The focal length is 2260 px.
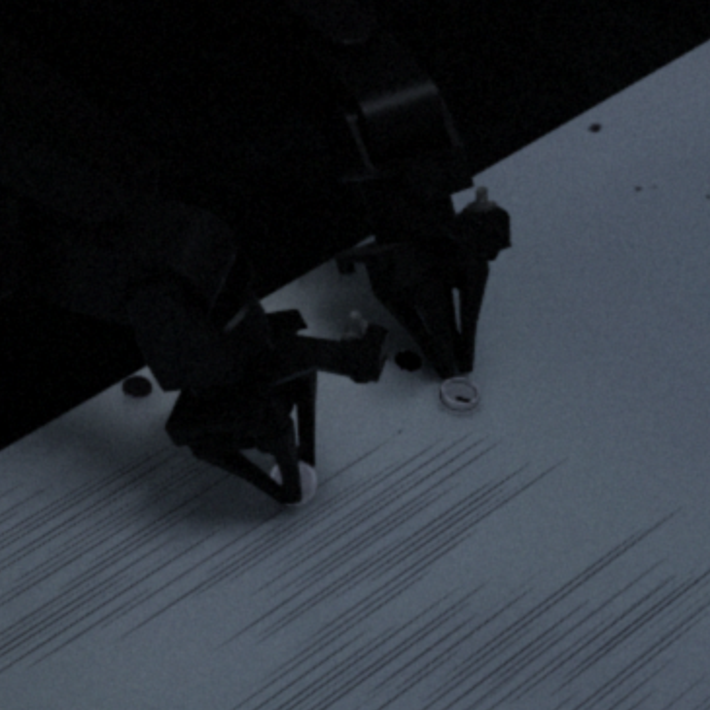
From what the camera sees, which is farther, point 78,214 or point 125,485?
point 125,485

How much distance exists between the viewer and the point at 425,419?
4.958 ft

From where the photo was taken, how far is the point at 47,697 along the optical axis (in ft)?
4.326

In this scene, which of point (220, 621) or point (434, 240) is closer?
point (220, 621)

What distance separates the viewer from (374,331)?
1344 mm

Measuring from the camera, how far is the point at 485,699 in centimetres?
135.4

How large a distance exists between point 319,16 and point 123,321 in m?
0.293

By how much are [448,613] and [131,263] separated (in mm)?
297

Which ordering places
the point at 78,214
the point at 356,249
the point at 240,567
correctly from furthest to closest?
1. the point at 356,249
2. the point at 240,567
3. the point at 78,214

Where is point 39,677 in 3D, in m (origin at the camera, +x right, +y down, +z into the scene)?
(-0.185, 0.190, 1.328)

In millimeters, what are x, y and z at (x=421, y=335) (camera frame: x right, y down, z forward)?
(45, -13, 1534)

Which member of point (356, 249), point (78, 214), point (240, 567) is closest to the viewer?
point (78, 214)

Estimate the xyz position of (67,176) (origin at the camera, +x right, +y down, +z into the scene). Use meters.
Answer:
(-0.169, -0.105, 1.327)

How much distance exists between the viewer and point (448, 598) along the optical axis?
1.405m

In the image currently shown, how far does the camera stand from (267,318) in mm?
1417

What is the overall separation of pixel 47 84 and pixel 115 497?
705mm

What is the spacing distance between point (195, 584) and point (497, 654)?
0.623ft

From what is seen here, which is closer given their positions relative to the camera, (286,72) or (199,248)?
(199,248)

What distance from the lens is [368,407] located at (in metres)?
1.513

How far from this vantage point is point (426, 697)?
1350 millimetres

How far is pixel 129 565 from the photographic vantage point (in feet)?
4.576

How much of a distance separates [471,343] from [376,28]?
221 millimetres

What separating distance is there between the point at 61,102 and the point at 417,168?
2.074 feet
